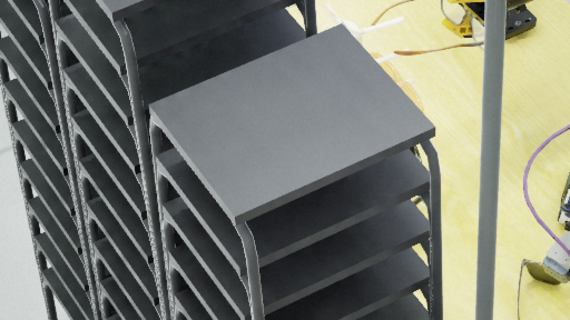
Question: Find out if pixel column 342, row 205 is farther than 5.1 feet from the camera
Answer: yes

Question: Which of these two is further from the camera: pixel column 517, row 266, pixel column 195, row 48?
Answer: Pixel column 517, row 266, by depth.

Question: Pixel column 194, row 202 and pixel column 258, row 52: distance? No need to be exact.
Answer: Somewhere around 1 foot.

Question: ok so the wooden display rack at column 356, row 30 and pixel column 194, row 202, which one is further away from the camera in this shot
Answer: the wooden display rack at column 356, row 30

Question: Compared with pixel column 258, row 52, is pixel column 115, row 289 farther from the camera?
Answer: yes

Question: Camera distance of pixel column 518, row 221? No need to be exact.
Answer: It's 10 feet away.

